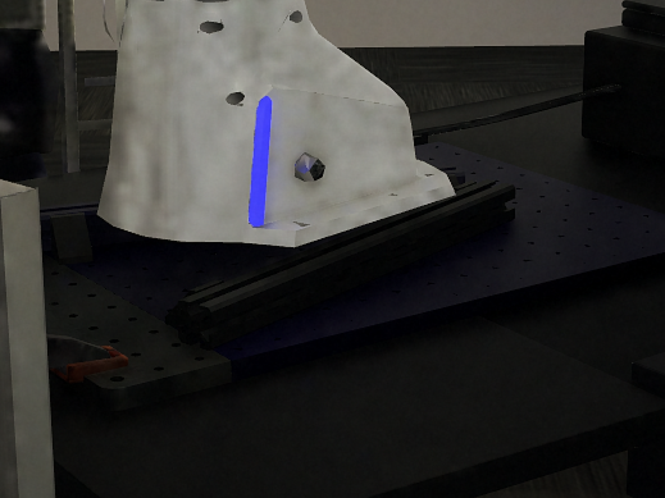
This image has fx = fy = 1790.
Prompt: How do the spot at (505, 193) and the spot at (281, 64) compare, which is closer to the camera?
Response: The spot at (281, 64) is the nearer one.

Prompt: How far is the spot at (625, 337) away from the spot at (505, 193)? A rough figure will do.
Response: They're about 19 cm apart.

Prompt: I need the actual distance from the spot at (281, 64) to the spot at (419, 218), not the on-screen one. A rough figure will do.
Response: Around 15 cm, point to point.

